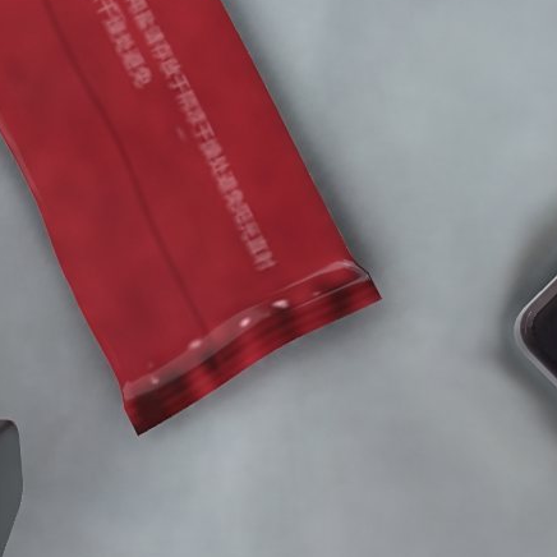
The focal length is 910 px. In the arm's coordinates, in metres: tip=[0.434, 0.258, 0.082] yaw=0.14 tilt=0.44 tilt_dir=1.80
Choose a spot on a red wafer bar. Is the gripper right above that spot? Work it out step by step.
Red wafer bar: at (187, 125)
Going straight down, the gripper lands at: (377, 443)
Offset right in the picture ≈ -0.038 m
Offset up in the picture ≈ 0.061 m
Picture right, in the arm's axes = (cos(yaw), sin(yaw)) = (cos(0.14), sin(0.14)) = (0.990, 0.140)
Picture up, in the arm's axes = (-sin(yaw), cos(yaw)) = (-0.140, 0.990)
Move = offset right × picture right + offset up × picture up = -0.038 × (0.990, 0.140) + 0.061 × (-0.140, 0.990) = (-0.046, 0.055) m
Target = tip + move = (0.434, 0.258) + (-0.046, 0.055) = (0.388, 0.313) m
Length of the move = √((-0.046)² + 0.055²) = 0.072 m
Lined up (within 0.02 m)? 0.072 ≥ 0.02, so no
